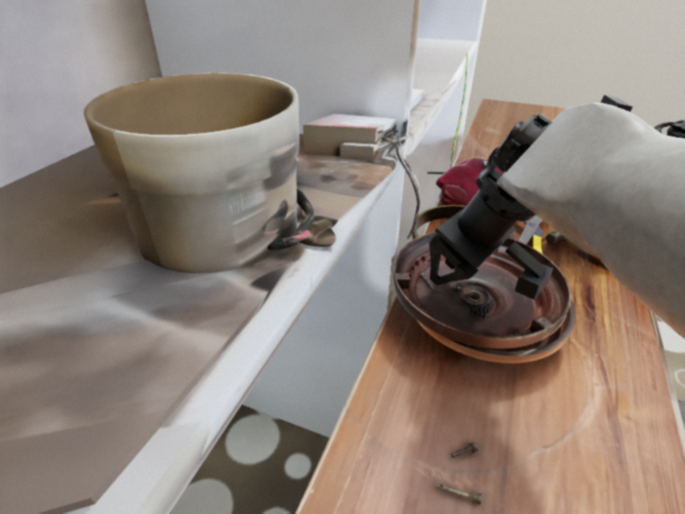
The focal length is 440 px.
The small carton at <344, 133> is how far from the camera? Answer: 53.0 cm or so.
Tell me if the spot at <642, 448> is farther away than the beige pot at <210, 197>. (yes/no) Answer: Yes.
Find the distance between the beige pot at <210, 197> and the spot at <380, 426>. Answer: Roughly 33.5 cm.
From where this photo was taken, how far away is the spot at <654, 417>? Answer: Roughly 51.8 cm from the viewpoint.
the depth at the spot at <380, 426>? Answer: That's 50.5 cm.
how far is the small carton at <344, 133> from the spot at <447, 402> in real life Answer: Somewhere around 34.7 cm.
Estimate the camera's range to the spot at <231, 178>. Answer: It's 30.5 cm away.
